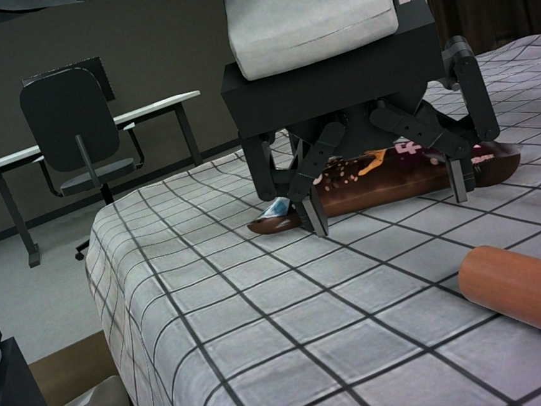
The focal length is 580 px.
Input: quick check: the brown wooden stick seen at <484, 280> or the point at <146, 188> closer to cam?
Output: Comparing the brown wooden stick seen at <484, 280> and the point at <146, 188>, the smaller distance from the camera belongs to the brown wooden stick seen at <484, 280>.
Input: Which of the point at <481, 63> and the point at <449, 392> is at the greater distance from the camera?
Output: When the point at <481, 63> and the point at <449, 392> are compared by camera distance, the farther is the point at <481, 63>.
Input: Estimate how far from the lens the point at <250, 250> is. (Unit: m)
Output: The point at <250, 250> appears at a camera distance of 0.427 m.
